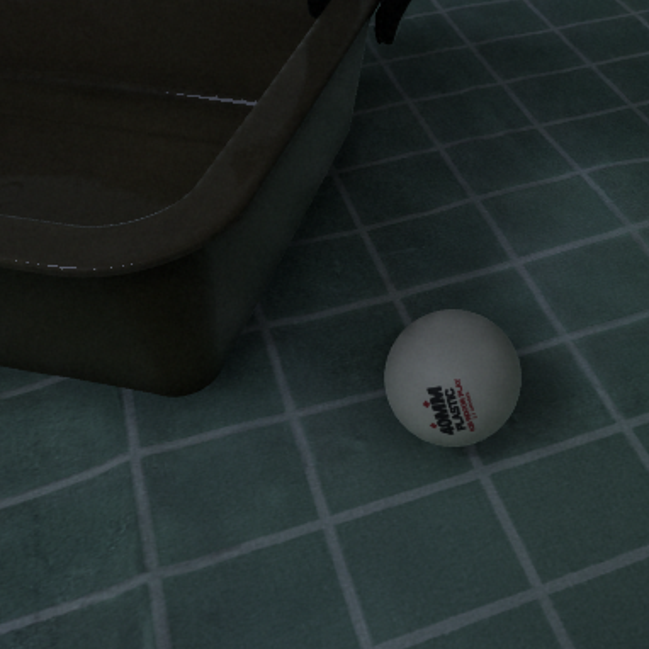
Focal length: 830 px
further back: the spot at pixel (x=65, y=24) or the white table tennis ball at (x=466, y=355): the spot at pixel (x=65, y=24)
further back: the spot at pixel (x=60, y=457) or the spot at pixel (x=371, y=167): the spot at pixel (x=371, y=167)
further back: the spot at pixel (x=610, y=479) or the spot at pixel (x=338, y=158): the spot at pixel (x=338, y=158)
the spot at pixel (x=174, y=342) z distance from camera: 24.3 cm
